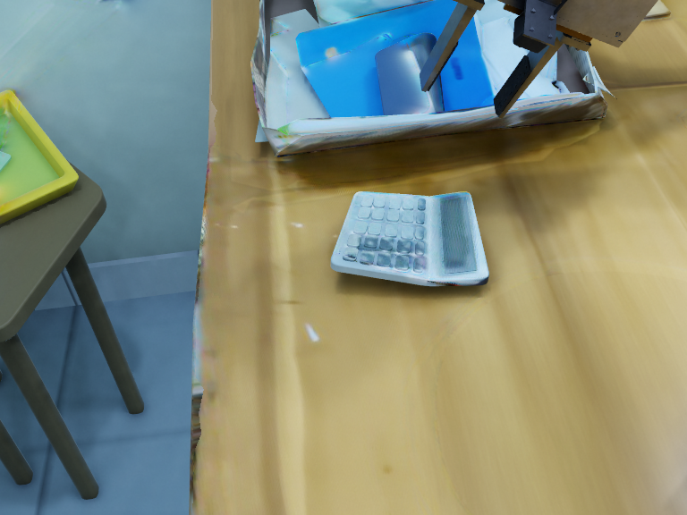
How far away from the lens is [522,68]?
2.289ft

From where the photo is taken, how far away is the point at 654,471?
1.867 ft

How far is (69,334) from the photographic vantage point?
68.60 inches

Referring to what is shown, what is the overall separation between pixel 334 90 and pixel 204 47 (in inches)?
24.17

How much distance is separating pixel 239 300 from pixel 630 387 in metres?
0.322

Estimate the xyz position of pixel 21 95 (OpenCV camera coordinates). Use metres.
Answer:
(-0.567, -0.285, 1.453)

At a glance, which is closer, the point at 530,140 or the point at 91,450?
the point at 530,140

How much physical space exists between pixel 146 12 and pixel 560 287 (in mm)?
947

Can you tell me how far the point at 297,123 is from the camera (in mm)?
775

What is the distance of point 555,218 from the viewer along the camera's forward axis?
0.758m

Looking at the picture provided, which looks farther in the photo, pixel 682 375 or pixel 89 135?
pixel 89 135

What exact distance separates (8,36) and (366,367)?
103.0 centimetres

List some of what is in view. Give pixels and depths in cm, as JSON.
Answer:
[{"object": "white calculator", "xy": [379, 238], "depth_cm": 71.7}]

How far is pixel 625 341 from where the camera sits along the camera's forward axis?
651 millimetres

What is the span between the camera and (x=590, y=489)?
563 millimetres

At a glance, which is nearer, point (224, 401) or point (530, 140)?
point (224, 401)

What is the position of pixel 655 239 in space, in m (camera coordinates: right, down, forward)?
(0.272, -0.016, 0.729)

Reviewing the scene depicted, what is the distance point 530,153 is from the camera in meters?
0.829
